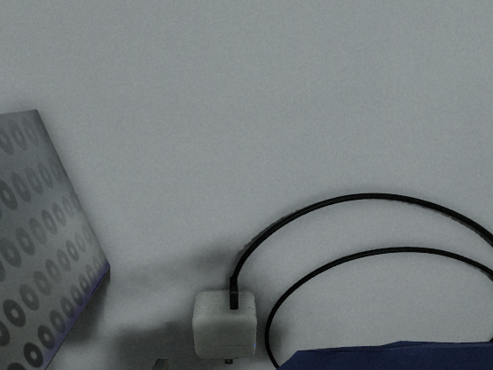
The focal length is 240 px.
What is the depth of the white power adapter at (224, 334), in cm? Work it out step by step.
Physical size ≈ 5.0 cm
Opposite edges: (224, 290), (224, 359)
Size in pixels = 359 - 290 = 69 px
Distance = focal length * physical size / size in pixels = 240 * 5.0 / 69 = 17.4 cm
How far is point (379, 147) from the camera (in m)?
0.14
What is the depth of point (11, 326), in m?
0.10
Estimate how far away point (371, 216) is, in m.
0.16
